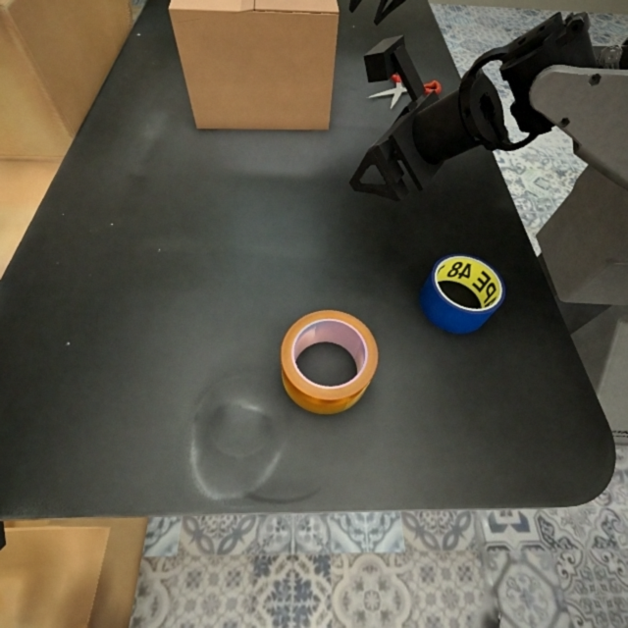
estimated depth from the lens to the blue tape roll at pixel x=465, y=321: 43.0 cm
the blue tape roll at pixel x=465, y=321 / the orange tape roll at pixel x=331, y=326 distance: 16.3 cm
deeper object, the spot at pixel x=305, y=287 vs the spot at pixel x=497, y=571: the spot at pixel x=497, y=571
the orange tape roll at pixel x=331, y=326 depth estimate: 40.5 cm
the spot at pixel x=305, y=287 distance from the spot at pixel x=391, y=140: 20.2 cm
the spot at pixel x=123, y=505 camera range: 34.2 cm
